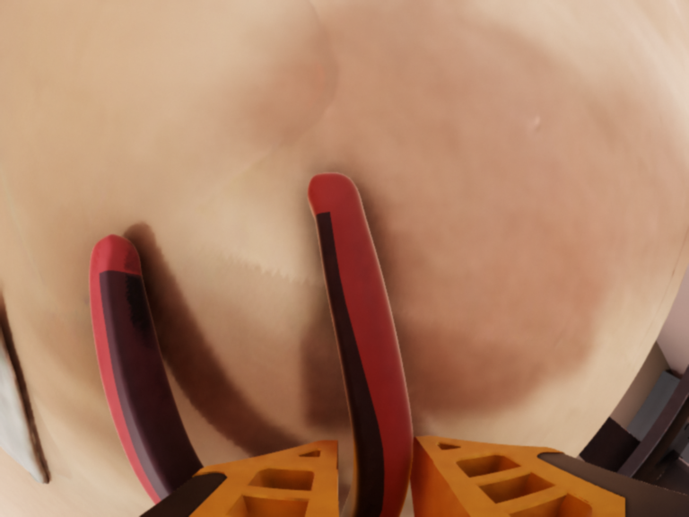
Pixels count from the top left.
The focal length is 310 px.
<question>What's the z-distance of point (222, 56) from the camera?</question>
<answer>7.2 centimeters.</answer>
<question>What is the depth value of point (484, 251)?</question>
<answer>8.6 centimeters.</answer>
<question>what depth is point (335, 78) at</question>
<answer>7.5 centimeters.</answer>
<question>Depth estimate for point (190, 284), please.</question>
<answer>8.2 centimeters.</answer>
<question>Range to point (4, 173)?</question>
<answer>6.8 centimeters.</answer>
